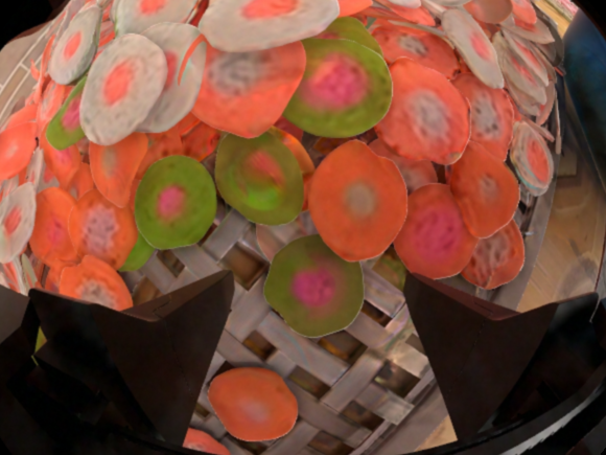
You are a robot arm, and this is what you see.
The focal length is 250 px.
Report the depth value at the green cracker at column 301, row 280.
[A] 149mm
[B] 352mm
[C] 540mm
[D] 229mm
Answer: [A] 149mm
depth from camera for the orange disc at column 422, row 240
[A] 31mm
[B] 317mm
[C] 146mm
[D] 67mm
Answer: [C] 146mm
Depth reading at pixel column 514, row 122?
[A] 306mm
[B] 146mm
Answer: [B] 146mm
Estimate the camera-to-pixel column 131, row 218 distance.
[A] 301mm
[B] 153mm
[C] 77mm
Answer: [B] 153mm
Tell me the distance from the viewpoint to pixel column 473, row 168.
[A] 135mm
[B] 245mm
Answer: [A] 135mm
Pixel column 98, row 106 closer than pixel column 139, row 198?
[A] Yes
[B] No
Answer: [A] Yes
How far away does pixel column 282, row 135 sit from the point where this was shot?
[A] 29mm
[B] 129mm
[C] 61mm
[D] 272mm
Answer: [B] 129mm
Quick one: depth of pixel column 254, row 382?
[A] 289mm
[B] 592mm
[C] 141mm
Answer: [C] 141mm
